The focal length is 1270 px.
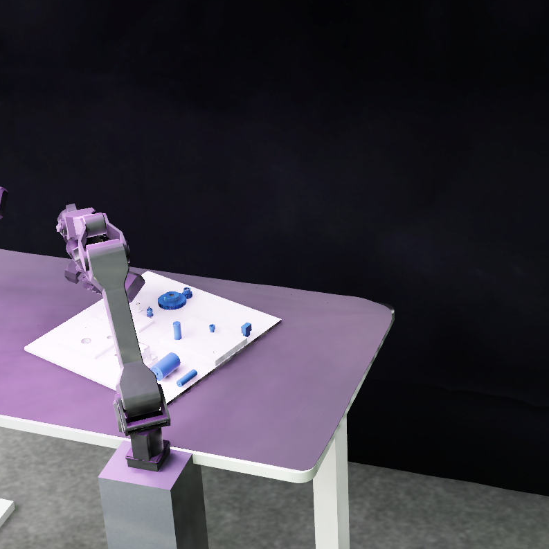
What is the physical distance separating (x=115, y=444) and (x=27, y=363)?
33.8cm

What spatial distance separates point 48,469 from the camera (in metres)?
3.657

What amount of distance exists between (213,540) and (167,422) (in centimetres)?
119.1

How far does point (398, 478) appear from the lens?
355.1 centimetres

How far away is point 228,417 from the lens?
240.4 centimetres

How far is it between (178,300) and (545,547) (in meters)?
1.229

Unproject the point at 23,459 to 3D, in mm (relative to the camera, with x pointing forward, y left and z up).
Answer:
(3702, 734, -540)

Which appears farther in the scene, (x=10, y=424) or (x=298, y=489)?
(x=298, y=489)

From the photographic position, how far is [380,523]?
3391mm

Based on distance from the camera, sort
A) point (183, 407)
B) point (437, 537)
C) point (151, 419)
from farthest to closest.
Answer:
point (437, 537), point (183, 407), point (151, 419)

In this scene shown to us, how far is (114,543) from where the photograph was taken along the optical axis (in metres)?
2.339

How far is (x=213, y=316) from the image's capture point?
270.9cm

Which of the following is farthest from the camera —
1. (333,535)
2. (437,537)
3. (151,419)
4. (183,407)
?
(437,537)

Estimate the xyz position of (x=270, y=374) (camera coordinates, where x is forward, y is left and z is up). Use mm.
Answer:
(2523, 8, -198)

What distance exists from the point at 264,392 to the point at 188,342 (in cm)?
22.2

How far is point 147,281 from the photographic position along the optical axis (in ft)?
9.367

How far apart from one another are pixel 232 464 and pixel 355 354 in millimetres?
407

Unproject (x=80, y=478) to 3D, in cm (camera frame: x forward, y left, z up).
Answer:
(361.2, 55.2, -58.2)

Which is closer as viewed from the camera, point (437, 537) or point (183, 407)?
point (183, 407)

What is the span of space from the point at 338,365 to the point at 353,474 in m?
1.105

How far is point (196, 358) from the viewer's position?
8.428 ft

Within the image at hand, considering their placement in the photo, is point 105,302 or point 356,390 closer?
point 105,302

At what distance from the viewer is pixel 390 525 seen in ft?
11.095
